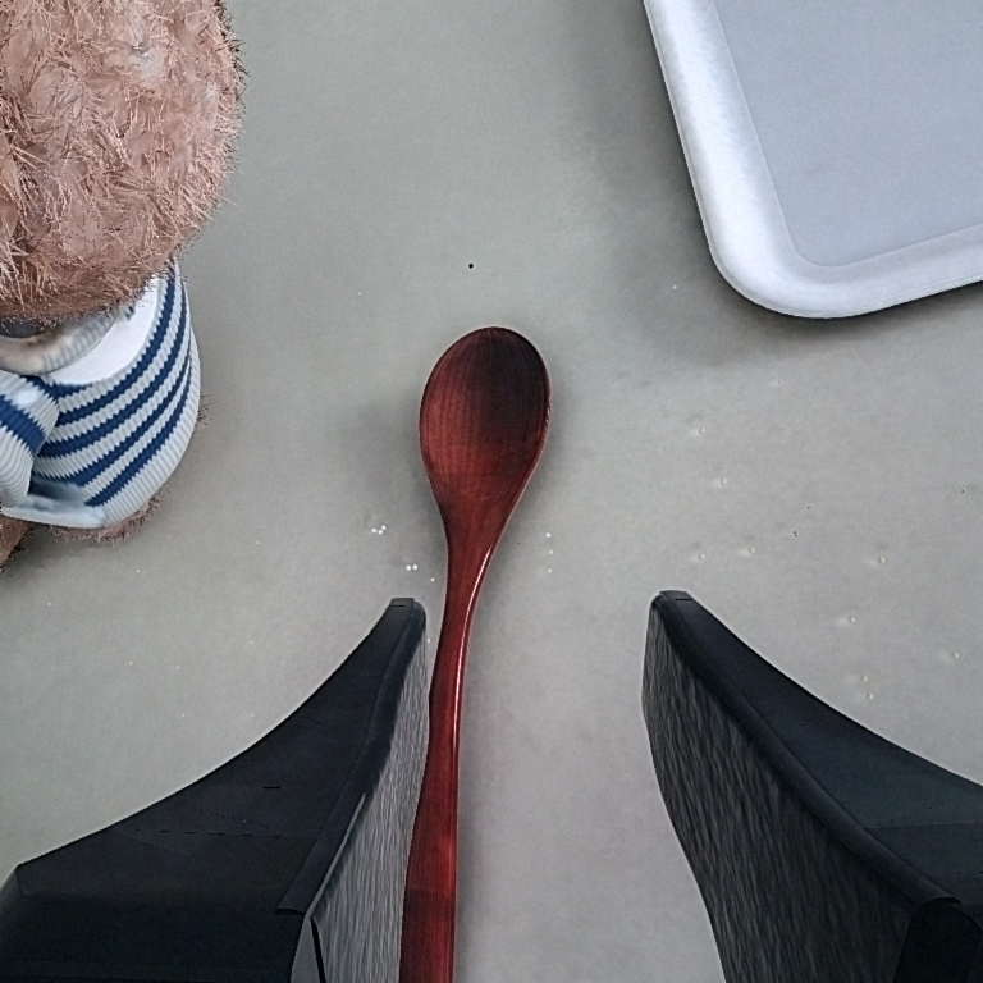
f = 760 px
Along the direction of approach, how far does the spot at pixel (315, 187) lie ahead of the tips? Report lengths in centimetres.
24.0
What's the horizontal offset of the spot at pixel (830, 63) from the tool tip in this view? Report lengths in centimetres. Positive means right.
+9.7
Is the arm lined up on the spot at pixel (315, 187), give or take 5 centimeters? Answer yes or no.
No
Across and up/down, how far is the spot at pixel (858, 60) from where the TCP is pointing? Report lengths in centimetres. Positive means right and down.
(+10.4, -10.0)
From the wrist camera's point of view, how high or low is the spot at pixel (830, 63) relative to the gripper's aim? Report lengths in centimetres. Positive means down.
-9.9
